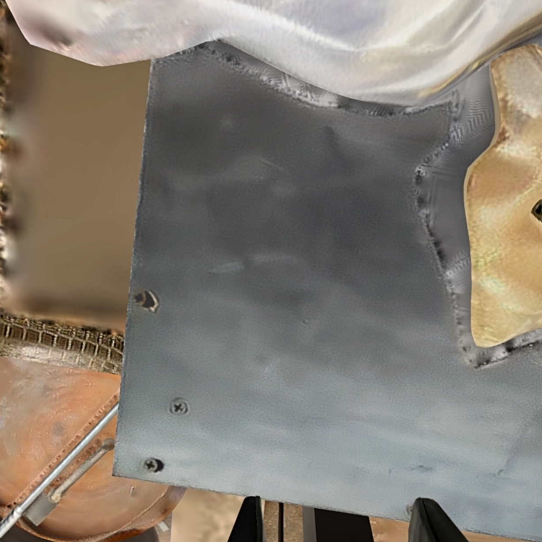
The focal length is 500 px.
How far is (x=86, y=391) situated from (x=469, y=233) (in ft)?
1.784

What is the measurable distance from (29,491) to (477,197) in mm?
687

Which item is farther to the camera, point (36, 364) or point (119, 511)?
point (119, 511)

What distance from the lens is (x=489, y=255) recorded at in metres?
0.198

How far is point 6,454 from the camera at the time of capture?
63.8 cm

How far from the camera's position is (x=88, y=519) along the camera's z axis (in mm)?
663

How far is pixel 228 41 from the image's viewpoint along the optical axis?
17.9 centimetres

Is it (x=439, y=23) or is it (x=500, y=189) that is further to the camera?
(x=500, y=189)

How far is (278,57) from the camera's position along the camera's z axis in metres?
0.174

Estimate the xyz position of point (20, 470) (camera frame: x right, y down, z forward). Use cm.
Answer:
(-32.3, 25.8, 64.5)

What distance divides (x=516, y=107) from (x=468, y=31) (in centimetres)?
4.6

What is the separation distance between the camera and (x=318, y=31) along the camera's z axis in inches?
5.88

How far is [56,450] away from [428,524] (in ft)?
2.131

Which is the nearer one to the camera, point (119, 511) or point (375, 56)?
point (375, 56)

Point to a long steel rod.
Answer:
(7, 520)

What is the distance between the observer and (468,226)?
0.195 meters

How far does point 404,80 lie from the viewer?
0.539 ft

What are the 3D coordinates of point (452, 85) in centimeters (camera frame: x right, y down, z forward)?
(6.5, -6.7, 17.8)
